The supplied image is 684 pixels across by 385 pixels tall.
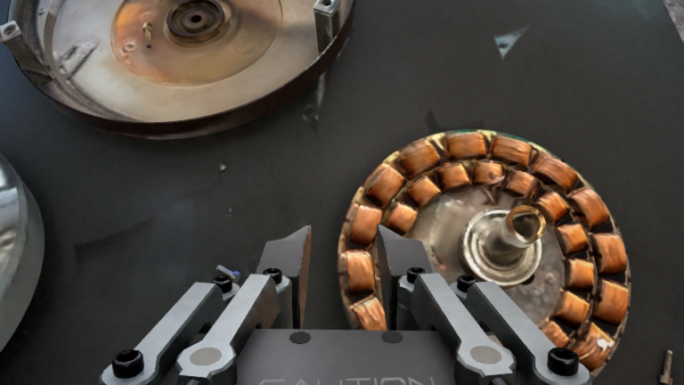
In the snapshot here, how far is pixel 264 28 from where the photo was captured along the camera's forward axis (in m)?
0.348

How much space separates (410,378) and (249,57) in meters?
0.269

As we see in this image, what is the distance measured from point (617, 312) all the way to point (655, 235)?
0.088 m

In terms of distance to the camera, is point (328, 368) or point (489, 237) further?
point (489, 237)

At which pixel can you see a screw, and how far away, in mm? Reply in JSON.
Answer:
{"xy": [664, 378], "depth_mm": 289}

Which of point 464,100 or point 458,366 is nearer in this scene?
point 458,366

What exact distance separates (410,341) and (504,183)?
18.6cm

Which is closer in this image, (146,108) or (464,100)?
(146,108)

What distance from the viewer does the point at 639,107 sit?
0.347 metres

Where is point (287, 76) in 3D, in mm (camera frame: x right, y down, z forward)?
(-32, -69, 321)

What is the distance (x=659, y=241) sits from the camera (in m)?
0.319

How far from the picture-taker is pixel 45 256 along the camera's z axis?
1.038 ft

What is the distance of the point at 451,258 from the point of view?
10.75 inches

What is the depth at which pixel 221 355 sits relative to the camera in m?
0.101

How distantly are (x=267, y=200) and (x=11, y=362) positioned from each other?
0.165 metres

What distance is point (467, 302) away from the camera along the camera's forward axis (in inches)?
5.25

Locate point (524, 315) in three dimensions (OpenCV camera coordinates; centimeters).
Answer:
(3.9, 2.6, 11.5)

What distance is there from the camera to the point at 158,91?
32.3cm
